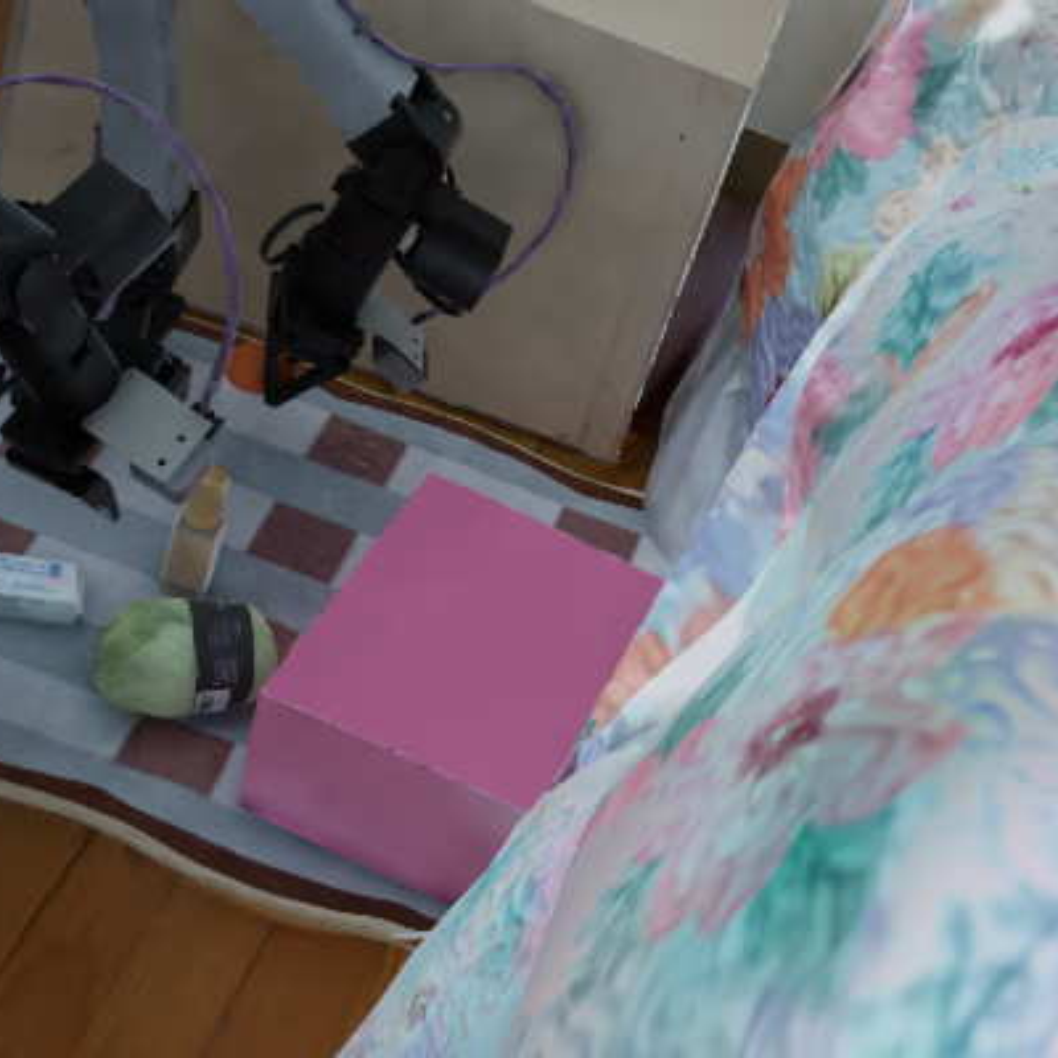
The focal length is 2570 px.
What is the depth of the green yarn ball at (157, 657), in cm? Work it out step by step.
Real size ≈ 12.5 cm
Opposite edges: (92, 657), (277, 657)
Size in pixels = 277 - 92 = 185 px
Distance = focal length * real size / size in pixels = 2570 * 12.5 / 185 = 173.6 cm
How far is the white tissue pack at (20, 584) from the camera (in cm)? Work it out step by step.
Real size ≈ 4.8 cm
Opposite edges: (16, 618), (25, 555)
Size in pixels = sqrt((25 - 16)^2 + (618 - 555)^2) = 64 px
Distance = focal length * real size / size in pixels = 2570 * 4.8 / 64 = 192.8 cm
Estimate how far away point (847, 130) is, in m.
1.995
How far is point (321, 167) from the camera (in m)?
2.084
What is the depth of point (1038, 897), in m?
0.785
